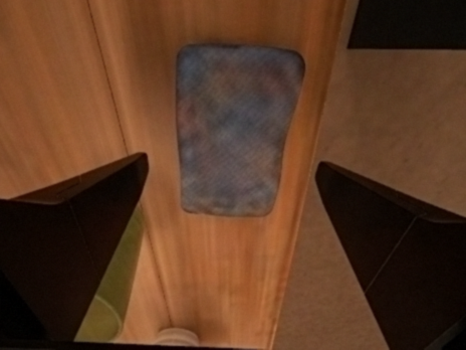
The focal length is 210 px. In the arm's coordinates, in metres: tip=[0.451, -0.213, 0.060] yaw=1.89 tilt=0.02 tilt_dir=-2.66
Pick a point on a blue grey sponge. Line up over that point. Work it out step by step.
Blue grey sponge: at (215, 127)
Where the gripper would land: (231, 149)
Gap right in the picture ≈ -0.010 m
Gap up in the picture ≈ 0.013 m
Picture right, in the arm's axes = (cos(yaw), sin(yaw)) = (cos(1.89), sin(1.89)) = (-0.314, 0.949)
Picture up, in the arm's axes = (-sin(yaw), cos(yaw)) = (-0.949, -0.314)
Move = gap right × picture right + gap up × picture up = -0.010 × (-0.314, 0.949) + 0.013 × (-0.949, -0.314) = (-0.009, -0.014) m
Target = tip + move = (0.451, -0.213) + (-0.009, -0.014) = (0.442, -0.227) m
Length of the move = √((-0.009)² + (-0.014)²) = 0.017 m
Lined up before the move (within 0.02 m)? 0.017 < 0.02, so yes
